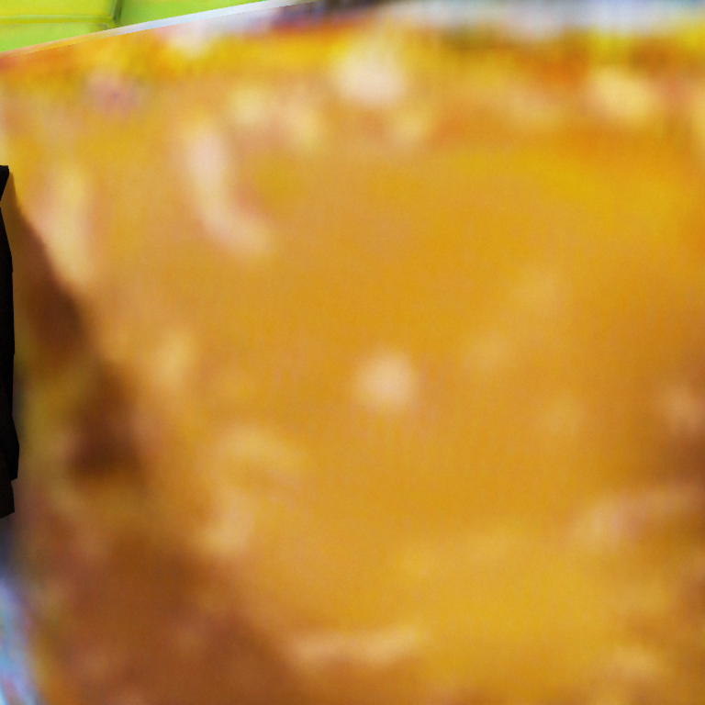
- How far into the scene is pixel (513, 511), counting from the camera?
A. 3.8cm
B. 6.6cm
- B.
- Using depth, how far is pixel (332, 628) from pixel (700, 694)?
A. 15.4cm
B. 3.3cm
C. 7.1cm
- B.
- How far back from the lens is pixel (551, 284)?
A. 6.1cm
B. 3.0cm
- A.
